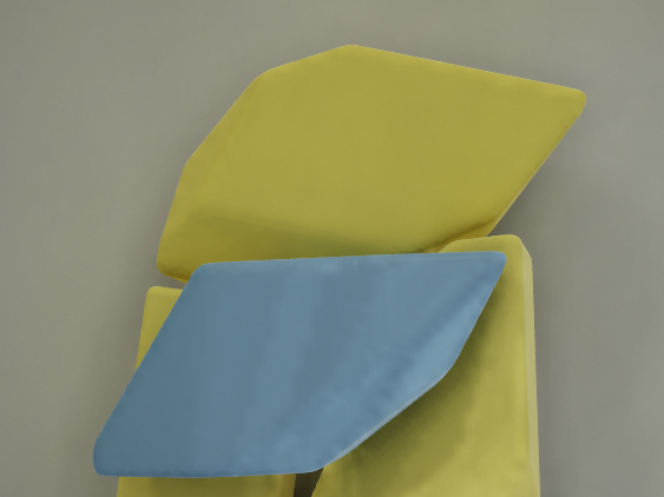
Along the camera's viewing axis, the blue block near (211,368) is forty-four centimetres out.
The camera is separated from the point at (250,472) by forty-four centimetres.
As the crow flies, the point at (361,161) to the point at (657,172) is twelve centimetres.
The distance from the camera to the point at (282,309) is forty-four centimetres.
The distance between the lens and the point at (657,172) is fifty-six centimetres.
